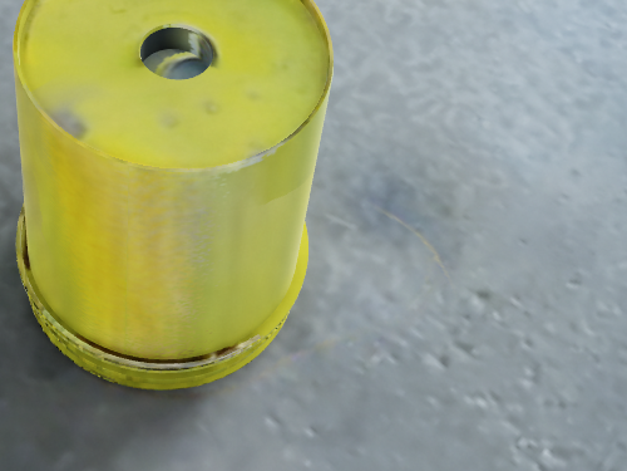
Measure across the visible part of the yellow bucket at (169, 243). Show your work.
Physical size ≈ 25.1 cm
Opposite edges: (24, 195), (309, 195)
Size in pixels = 309 − 24 = 285 px
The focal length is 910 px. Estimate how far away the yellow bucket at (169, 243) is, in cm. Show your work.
Depth = focal length × physical size ÷ size in pixels = 910 × 25.1 ÷ 285 = 80.1 cm
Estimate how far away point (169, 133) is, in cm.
69.9
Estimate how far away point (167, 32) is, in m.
0.759
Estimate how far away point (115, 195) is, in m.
0.701
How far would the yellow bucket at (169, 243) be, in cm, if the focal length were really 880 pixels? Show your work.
Depth = focal length × physical size ÷ size in pixels = 880 × 25.1 ÷ 285 = 77.5 cm
